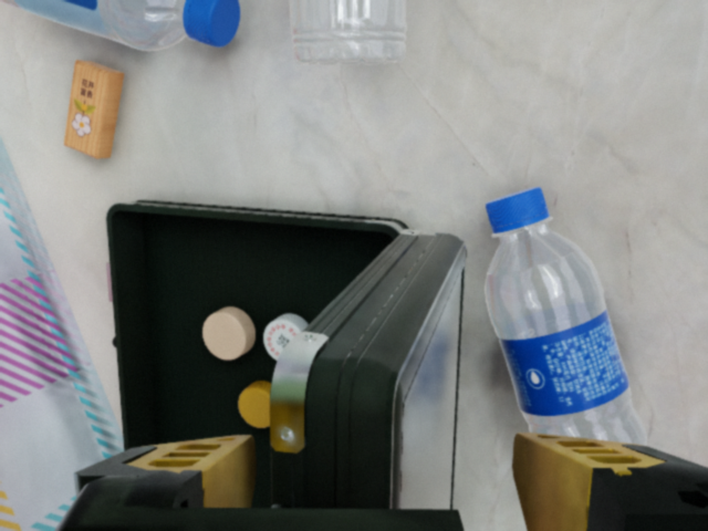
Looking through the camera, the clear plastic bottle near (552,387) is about 33.7 cm away.
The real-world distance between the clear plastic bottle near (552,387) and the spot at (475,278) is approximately 8.6 cm.
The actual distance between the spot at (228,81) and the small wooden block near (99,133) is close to 10.0 cm.
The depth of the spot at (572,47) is 35.2 cm.
